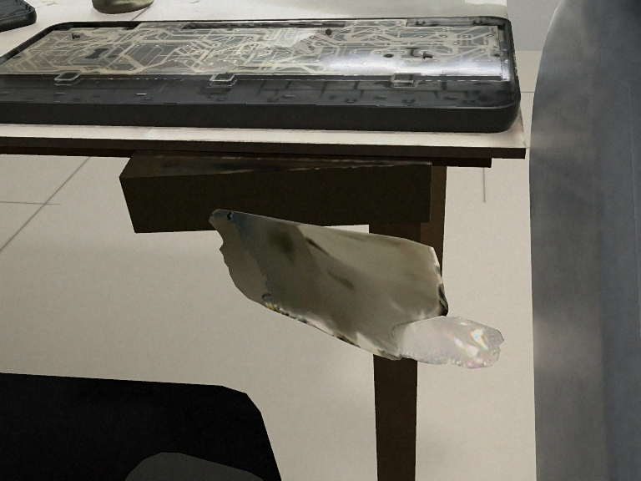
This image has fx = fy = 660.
> How far from the camera would you say the keyboard circuit membrane at pixel (x=369, y=44) is?
0.559 metres
> So which is further, the crumpled sheet at pixel (x=392, y=281) or the surface at (x=612, y=193)?
the crumpled sheet at pixel (x=392, y=281)
> Need depth of the surface at (x=233, y=473) from the camera.
0.252 metres
> how far is it the crumpled sheet at pixel (x=392, y=281) to the keyboard circuit membrane at pixel (x=369, y=44)
0.229 metres
> Work out how far the surface at (x=540, y=452) is from the camera's viewpoint.
0.291 metres
